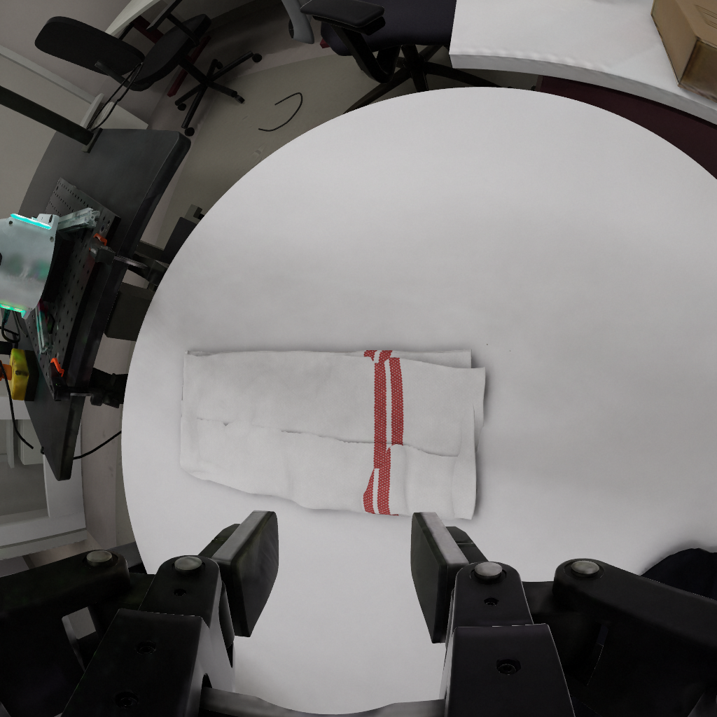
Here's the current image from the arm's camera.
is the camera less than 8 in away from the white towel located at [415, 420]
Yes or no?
no
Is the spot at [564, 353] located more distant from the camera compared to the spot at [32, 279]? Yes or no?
no
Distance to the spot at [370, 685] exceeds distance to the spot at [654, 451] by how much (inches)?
approximately 2.5 in
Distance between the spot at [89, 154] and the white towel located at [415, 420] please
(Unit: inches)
approximately 31.4 in
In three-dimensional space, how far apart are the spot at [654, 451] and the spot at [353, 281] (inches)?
approximately 12.0 in
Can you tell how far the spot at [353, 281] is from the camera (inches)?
approximately 12.4 in
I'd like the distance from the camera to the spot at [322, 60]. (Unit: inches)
approximately 50.9 in
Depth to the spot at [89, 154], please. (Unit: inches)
approximately 19.3 in
